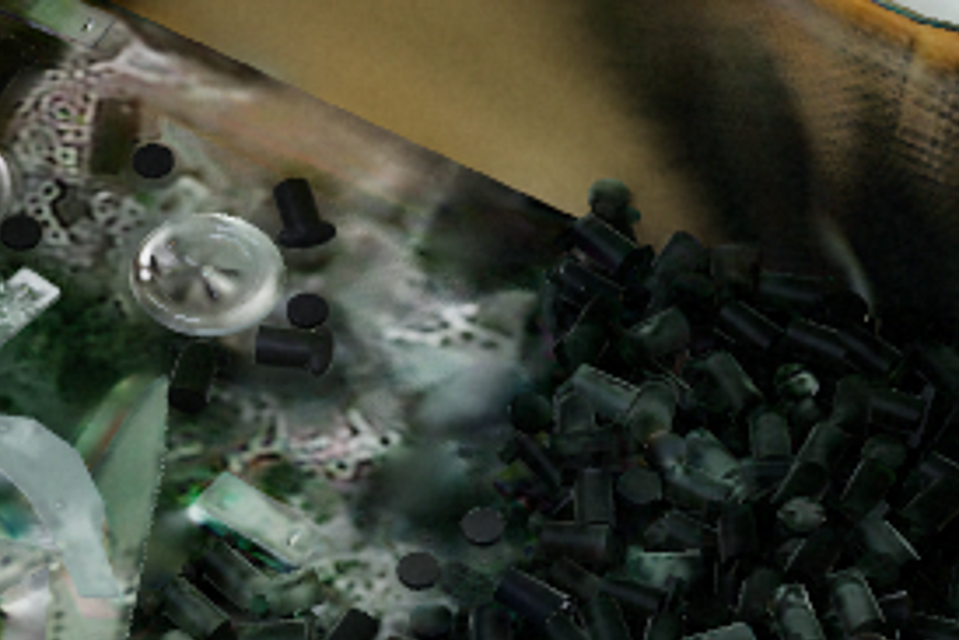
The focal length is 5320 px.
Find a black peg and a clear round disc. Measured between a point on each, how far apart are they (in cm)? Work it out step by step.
Black peg: pixel (792, 487), depth ≈ 115.4 cm
Clear round disc: pixel (225, 260), depth ≈ 122.1 cm
Gap across the image ≈ 14.0 cm
Depth gap = 122.1 - 115.4 = 6.7 cm
Total distance = sqrt(gap across the image^2 + depth gap^2) = sqrt(14.0^2 + 6.7^2) = 15.5 cm
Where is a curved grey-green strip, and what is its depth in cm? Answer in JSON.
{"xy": [61, 494], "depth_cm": 117.2}
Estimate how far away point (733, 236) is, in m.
1.219
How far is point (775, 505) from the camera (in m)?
1.152
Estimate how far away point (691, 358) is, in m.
1.204
